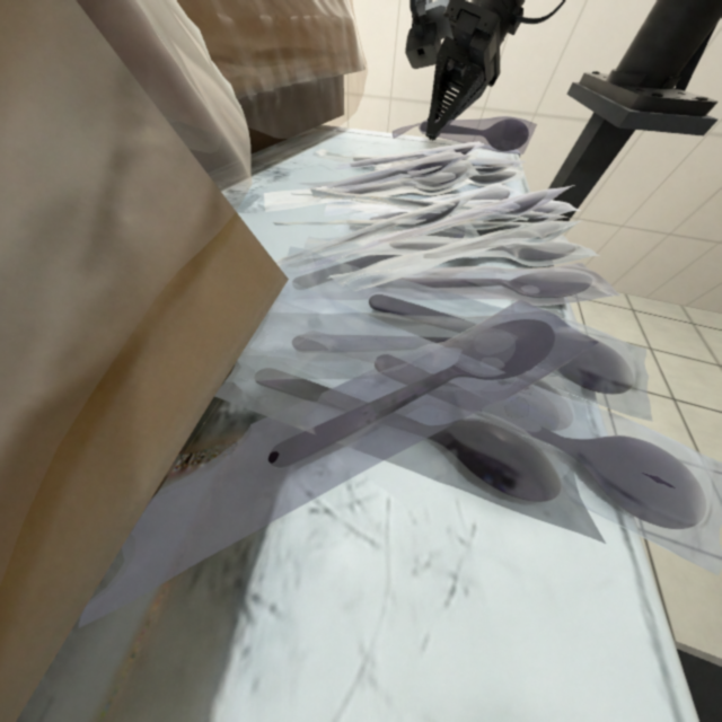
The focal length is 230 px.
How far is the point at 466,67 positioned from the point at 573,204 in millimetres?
250

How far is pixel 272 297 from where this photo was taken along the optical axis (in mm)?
60

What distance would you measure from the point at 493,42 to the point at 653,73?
0.582 feet

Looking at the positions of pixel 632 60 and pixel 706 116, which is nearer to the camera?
pixel 706 116

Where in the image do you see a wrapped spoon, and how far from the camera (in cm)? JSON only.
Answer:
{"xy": [499, 140], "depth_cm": 31.1}

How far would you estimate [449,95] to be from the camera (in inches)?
12.59

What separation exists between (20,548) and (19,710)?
0.015 metres

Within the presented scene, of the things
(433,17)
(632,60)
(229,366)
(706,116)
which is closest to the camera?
(229,366)

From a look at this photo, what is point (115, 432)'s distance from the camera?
0.032 m

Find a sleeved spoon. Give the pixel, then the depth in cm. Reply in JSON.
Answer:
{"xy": [390, 271], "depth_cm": 13.9}

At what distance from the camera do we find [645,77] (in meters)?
0.257

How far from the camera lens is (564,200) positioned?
36.5 cm

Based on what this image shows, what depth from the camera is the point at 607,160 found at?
321mm

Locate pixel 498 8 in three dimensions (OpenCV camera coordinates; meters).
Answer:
(0.156, -0.402, 0.264)

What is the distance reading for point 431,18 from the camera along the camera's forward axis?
0.997ft

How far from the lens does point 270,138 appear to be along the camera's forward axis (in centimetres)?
33.4

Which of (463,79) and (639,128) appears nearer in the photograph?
(639,128)

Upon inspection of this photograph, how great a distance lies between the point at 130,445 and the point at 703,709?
0.298 m

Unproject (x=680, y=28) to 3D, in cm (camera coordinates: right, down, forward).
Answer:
(32.1, -33.3, 23.2)
